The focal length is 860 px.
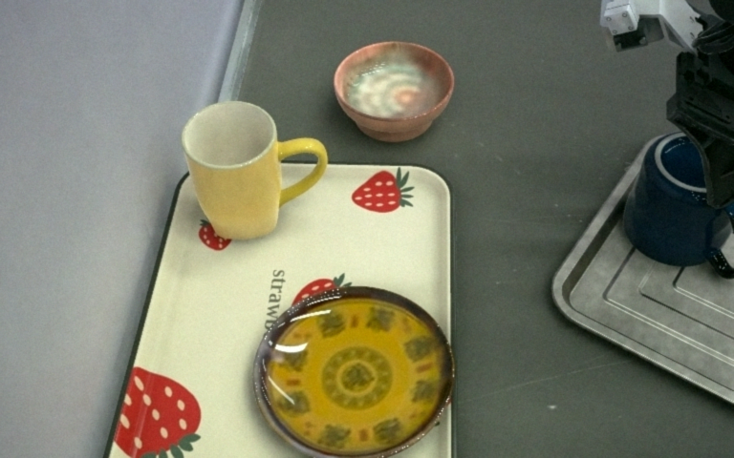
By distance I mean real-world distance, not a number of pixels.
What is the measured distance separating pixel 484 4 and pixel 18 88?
625 millimetres

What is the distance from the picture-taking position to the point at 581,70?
3.017ft

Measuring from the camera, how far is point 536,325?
0.72 metres

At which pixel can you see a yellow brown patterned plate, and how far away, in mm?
(343, 383), 674 mm

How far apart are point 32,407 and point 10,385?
3.6cm

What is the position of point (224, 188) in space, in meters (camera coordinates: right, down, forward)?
(-0.117, -0.033, 0.707)

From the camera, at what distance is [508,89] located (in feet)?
2.96

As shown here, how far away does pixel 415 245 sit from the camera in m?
0.77

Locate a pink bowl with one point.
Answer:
(400,92)

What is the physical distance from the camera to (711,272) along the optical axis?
742 millimetres

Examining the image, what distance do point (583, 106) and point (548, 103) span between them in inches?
1.41

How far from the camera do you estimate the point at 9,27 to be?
490 millimetres

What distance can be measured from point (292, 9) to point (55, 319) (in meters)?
0.55

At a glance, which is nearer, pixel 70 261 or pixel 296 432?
pixel 70 261

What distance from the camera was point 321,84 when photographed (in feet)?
3.01

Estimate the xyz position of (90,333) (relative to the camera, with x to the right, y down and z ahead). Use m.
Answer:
(-0.201, 0.076, 0.628)

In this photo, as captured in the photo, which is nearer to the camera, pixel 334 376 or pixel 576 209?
pixel 334 376

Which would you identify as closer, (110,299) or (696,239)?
(110,299)

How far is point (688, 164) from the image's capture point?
71.0 cm
